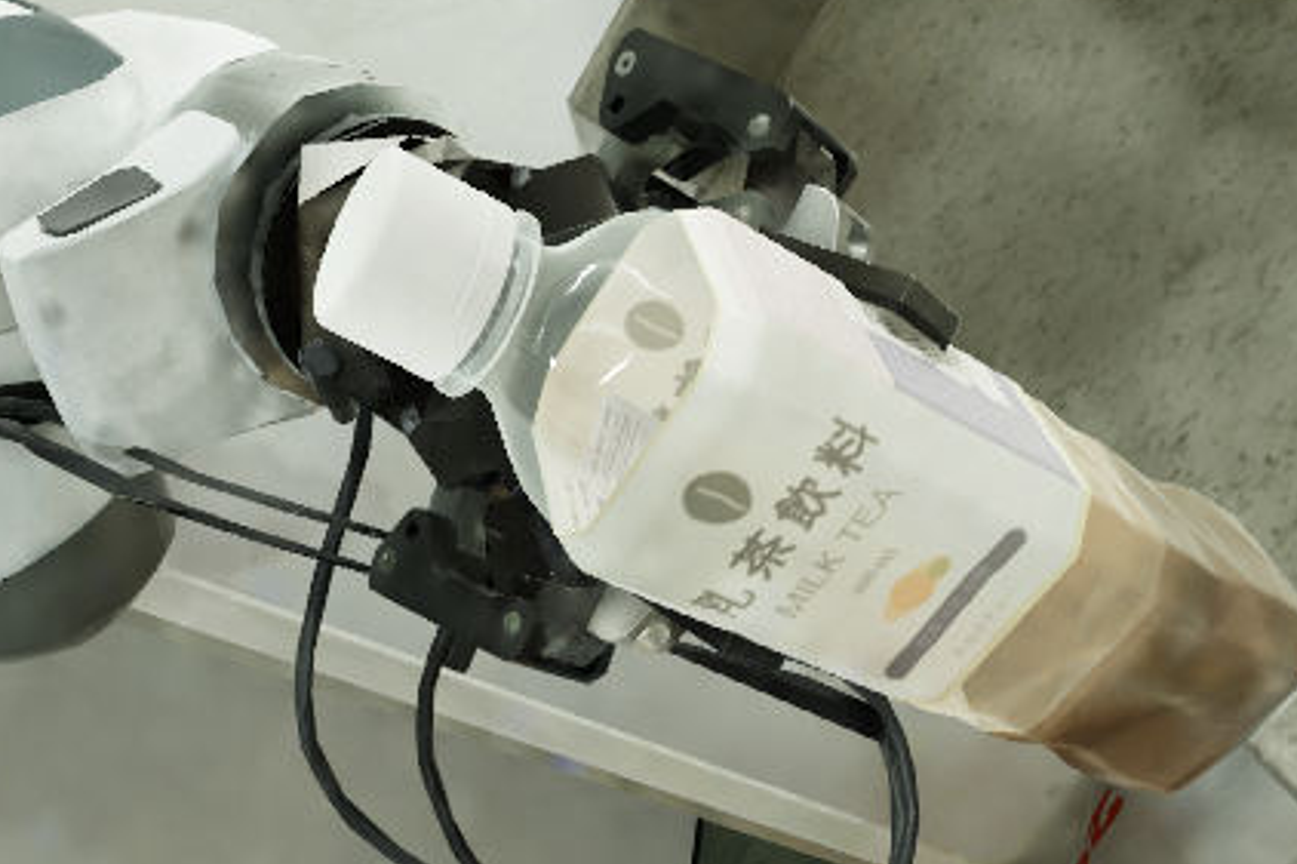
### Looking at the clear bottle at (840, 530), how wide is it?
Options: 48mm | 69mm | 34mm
69mm

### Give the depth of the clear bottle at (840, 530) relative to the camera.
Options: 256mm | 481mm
256mm

